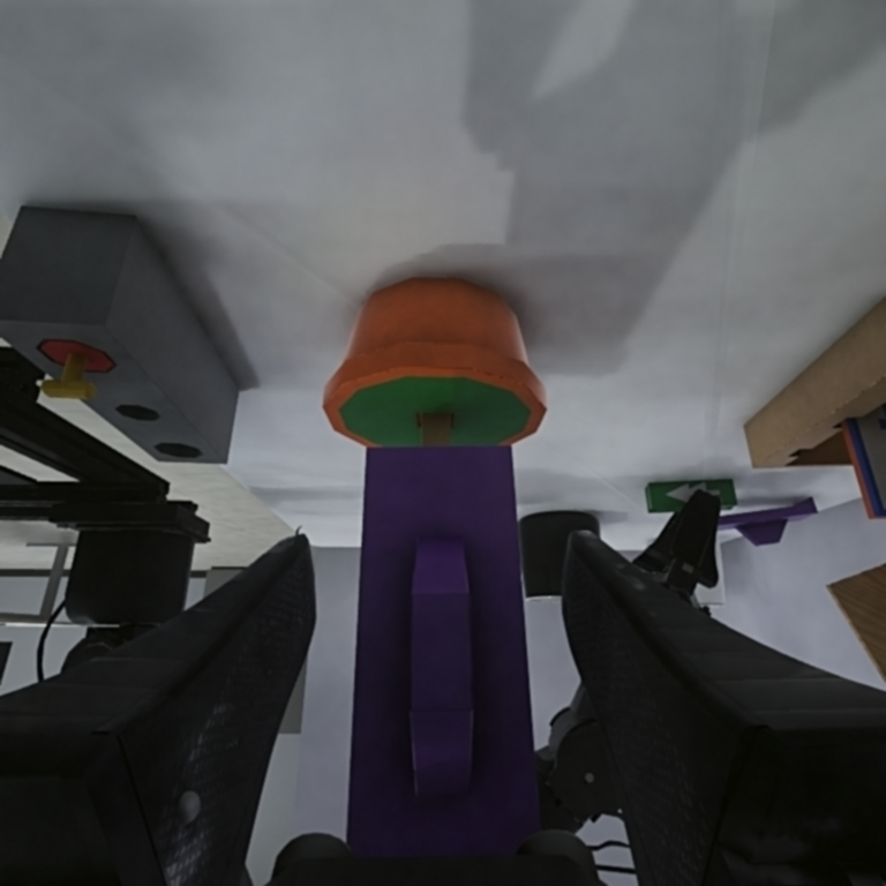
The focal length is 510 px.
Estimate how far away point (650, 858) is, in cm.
7.4
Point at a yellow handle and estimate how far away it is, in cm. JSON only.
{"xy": [74, 387], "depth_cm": 16.6}
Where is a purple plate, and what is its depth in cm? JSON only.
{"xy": [467, 733], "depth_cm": 8.4}
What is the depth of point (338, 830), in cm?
70.4
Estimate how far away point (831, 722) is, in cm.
5.0
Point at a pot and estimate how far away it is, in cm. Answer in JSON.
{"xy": [410, 365], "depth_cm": 17.5}
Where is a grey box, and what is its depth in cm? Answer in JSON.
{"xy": [152, 354], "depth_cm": 18.8}
